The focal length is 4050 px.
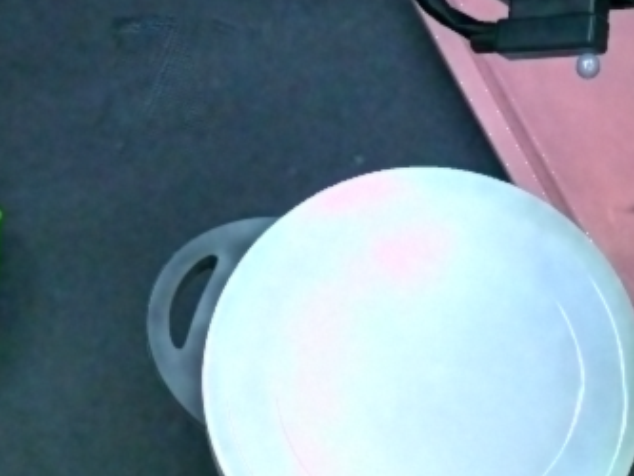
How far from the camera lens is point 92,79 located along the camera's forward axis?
3.741 feet

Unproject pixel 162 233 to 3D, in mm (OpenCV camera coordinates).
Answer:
(-43, -1, 1129)

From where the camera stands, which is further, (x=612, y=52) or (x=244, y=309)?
(x=612, y=52)

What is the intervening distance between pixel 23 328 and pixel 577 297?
157mm

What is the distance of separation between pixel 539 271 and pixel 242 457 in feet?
0.312

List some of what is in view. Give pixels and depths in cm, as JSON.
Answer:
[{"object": "white round pot", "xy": [231, 248], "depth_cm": 107.9}, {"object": "white round container", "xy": [398, 360], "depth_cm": 107.0}]

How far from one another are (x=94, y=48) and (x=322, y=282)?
114mm

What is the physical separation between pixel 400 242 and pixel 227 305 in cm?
5.0

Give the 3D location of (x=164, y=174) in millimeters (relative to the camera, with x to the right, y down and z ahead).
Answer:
(-43, -18, 1133)

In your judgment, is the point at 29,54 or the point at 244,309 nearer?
the point at 244,309

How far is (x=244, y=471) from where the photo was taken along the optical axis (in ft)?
3.456

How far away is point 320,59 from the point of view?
1.145 meters

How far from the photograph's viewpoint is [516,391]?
1.069 metres

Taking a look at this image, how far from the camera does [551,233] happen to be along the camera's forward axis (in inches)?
42.36

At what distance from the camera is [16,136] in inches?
44.67

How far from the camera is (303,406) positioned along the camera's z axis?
1065 millimetres

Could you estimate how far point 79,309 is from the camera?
1121 mm
